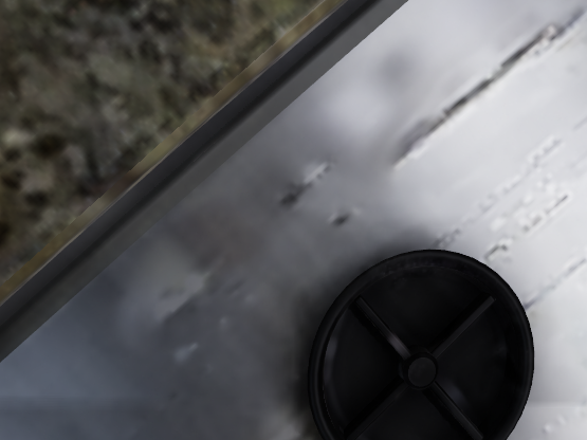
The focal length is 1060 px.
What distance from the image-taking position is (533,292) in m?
0.419

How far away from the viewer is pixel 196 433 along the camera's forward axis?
0.414 m

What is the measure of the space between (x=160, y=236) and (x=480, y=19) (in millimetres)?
147

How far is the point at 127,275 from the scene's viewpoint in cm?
40.8

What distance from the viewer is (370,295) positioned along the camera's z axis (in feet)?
1.325

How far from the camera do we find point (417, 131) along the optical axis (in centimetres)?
41.1

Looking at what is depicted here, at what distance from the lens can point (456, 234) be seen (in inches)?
16.34

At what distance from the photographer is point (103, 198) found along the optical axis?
0.260 meters

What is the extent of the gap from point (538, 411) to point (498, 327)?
4.5cm

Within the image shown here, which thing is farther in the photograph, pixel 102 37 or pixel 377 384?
pixel 377 384

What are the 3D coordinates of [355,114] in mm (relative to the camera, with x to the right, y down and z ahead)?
(24, -40, 408)

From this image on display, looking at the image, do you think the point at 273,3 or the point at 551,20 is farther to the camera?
the point at 551,20

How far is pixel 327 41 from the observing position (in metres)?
0.402

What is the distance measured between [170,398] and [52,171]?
0.175m

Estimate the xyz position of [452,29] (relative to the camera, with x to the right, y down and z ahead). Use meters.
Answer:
(0.060, -0.072, 0.408)

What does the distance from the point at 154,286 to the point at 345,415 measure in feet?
0.290
